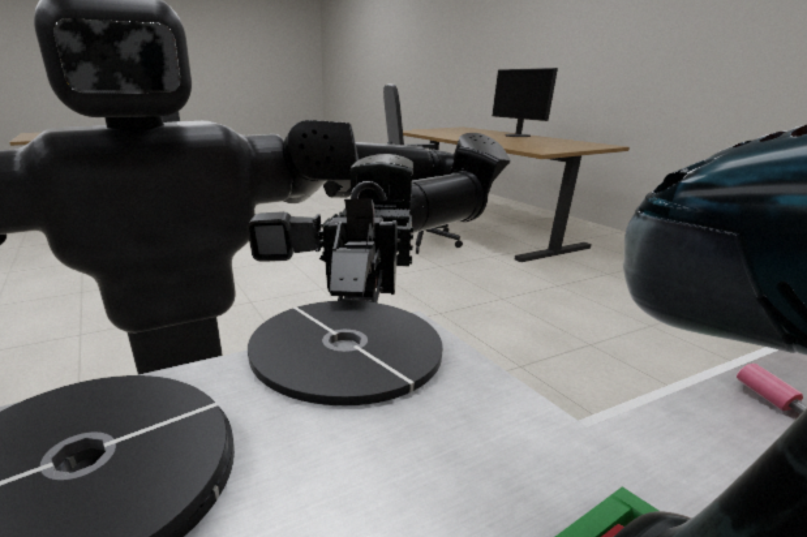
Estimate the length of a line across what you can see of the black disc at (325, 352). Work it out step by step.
Actual size: about 13.4 cm
Edge pixels: (248, 352), (441, 352)
Size in pixels = 441 - 248 = 193 px
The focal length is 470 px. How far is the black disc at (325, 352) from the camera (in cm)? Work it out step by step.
Distance from the camera = focal length * actual size / size in pixels = 470 * 13.4 / 193 = 32.6 cm
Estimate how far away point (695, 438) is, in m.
0.256
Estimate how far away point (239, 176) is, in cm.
65.2
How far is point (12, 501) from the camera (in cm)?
20.3
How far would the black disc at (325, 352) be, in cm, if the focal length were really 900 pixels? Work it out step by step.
Distance from the camera = focal length * actual size / size in pixels = 900 * 13.4 / 193 = 62.5 cm
